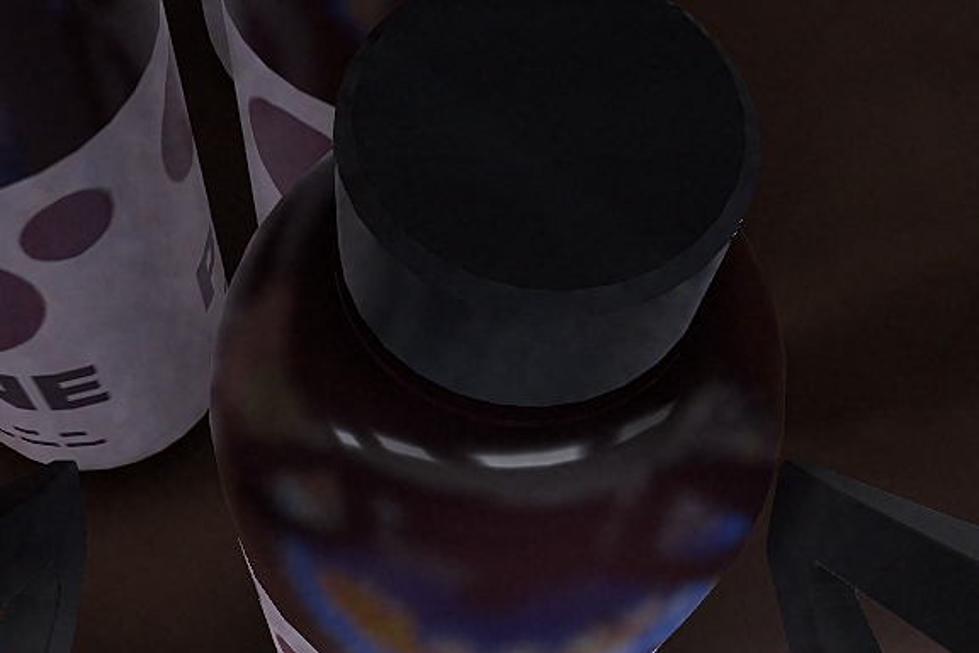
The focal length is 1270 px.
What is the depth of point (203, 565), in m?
0.284
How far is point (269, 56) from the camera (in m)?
0.187
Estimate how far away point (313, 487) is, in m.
0.121
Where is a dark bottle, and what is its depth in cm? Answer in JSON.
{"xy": [556, 174], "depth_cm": 9.5}
